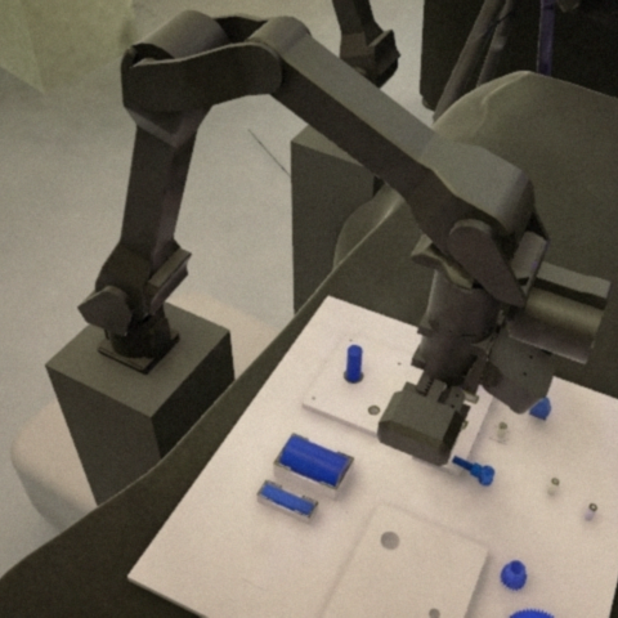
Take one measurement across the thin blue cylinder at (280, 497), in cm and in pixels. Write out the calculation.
Real span ≈ 5.0 cm
Endpoints: (262, 490), (311, 510)
Span in the image = √((311 - 262)² + (510 - 490)²) = 53 px
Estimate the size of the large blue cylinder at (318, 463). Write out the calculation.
Real span ≈ 5.9 cm
Endpoints: (284, 449), (342, 473)
Span in the image = √((342 - 284)² + (473 - 449)²) = 63 px
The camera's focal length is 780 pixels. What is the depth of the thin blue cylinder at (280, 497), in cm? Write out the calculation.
Distance = focal length × real span / span in the image = 780 × 5.0 / 53 = 73.6 cm
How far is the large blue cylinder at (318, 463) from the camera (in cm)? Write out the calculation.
Distance = focal length × real span / span in the image = 780 × 5.9 / 63 = 73.0 cm
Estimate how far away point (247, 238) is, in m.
2.123
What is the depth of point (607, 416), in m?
0.812
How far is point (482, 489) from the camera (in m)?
0.741
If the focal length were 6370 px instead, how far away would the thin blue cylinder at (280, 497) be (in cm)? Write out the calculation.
Distance = focal length × real span / span in the image = 6370 × 5.0 / 53 = 600.9 cm
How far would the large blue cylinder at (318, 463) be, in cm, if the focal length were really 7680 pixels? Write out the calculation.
Distance = focal length × real span / span in the image = 7680 × 5.9 / 63 = 719.2 cm
